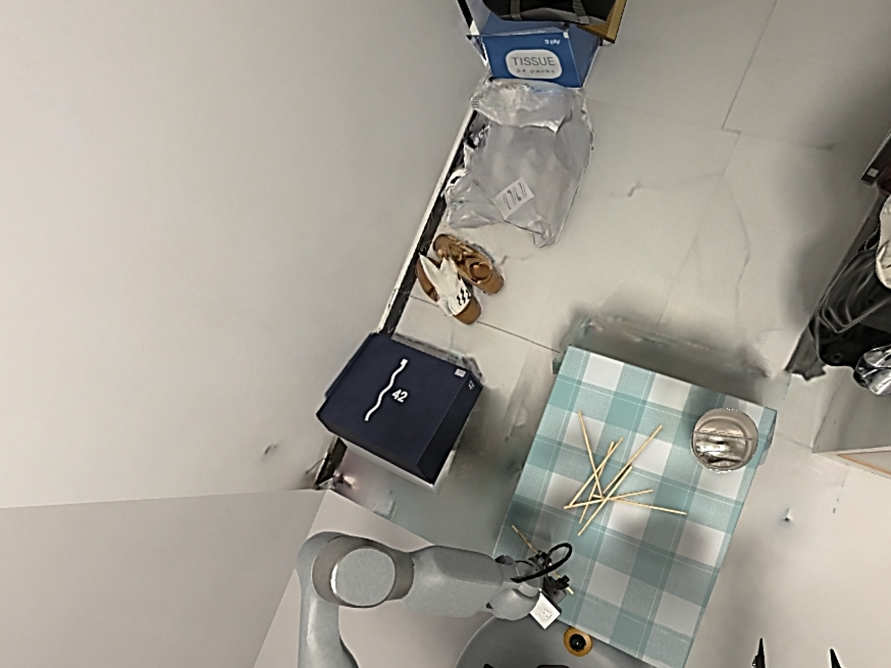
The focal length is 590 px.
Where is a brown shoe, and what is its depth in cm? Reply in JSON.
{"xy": [482, 268], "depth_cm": 194.2}
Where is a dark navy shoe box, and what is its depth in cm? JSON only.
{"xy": [408, 409], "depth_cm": 175.8}
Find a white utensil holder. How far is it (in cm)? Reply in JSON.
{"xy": [735, 447], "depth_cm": 124.1}
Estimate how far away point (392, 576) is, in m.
0.82
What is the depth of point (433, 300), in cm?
195.2
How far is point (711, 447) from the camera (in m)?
1.25
